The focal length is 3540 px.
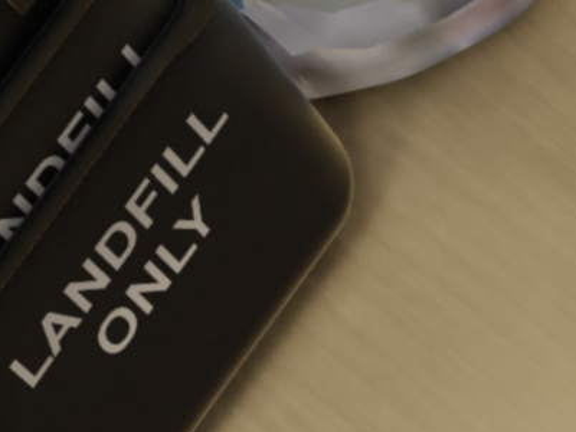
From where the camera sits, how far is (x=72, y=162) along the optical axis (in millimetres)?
1131

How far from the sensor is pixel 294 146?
4.006ft

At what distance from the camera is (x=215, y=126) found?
1182 millimetres

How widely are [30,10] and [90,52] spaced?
3.3cm

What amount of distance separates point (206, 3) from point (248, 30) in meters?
0.046

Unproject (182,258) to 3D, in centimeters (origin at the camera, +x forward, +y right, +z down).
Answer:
(120.0, -3.6, 1.4)

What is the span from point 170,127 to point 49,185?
0.178 ft

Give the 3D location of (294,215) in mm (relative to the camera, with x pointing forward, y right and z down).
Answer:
(1237, 2, 0)

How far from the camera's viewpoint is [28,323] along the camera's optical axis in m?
1.154

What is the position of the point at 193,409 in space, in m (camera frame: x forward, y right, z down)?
(1.244, -0.033, 0.068)

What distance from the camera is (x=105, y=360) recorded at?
1.194 metres

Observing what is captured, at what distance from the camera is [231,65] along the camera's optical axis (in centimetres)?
117.7

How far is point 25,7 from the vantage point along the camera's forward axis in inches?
41.79

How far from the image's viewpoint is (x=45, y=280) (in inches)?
45.32

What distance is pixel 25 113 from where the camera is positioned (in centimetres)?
111.0
